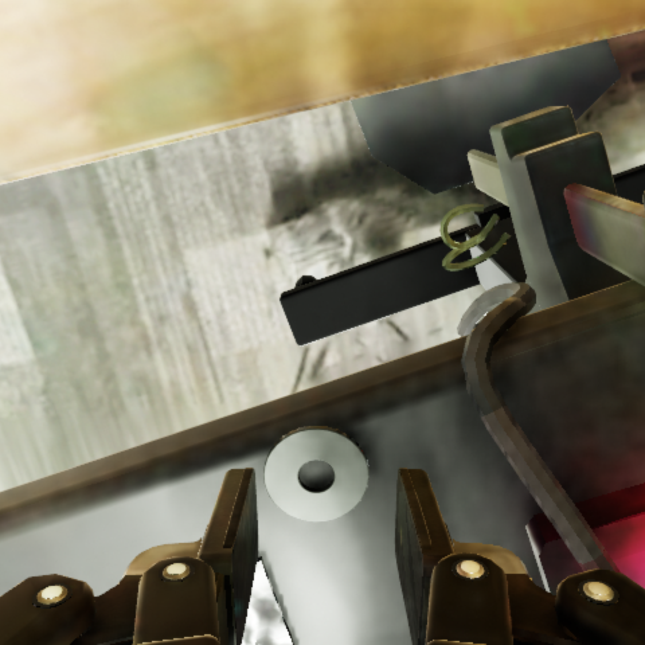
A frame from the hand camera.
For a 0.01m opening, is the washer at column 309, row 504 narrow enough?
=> no
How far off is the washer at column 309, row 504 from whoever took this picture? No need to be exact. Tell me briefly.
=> Depth: 0.17m.
